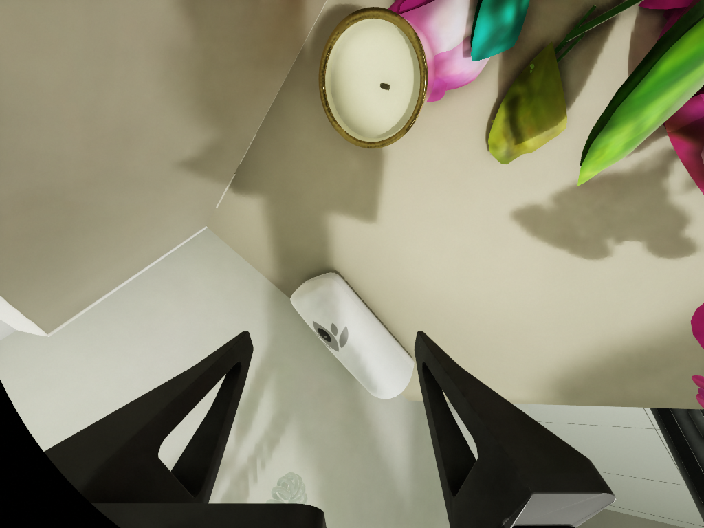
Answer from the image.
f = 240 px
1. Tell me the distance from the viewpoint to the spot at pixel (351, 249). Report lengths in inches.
Its depth is about 10.6 inches.
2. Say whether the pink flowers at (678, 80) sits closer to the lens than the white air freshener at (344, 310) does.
yep
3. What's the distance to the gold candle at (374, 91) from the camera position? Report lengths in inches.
Estimated at 4.7 inches.
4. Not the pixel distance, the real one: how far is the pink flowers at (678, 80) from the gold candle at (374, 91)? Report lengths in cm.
About 10.7 centimeters, straight-line.
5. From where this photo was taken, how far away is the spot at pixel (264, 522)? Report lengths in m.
Roughly 0.047 meters.
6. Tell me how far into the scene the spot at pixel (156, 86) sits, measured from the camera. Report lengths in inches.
That's 4.0 inches.
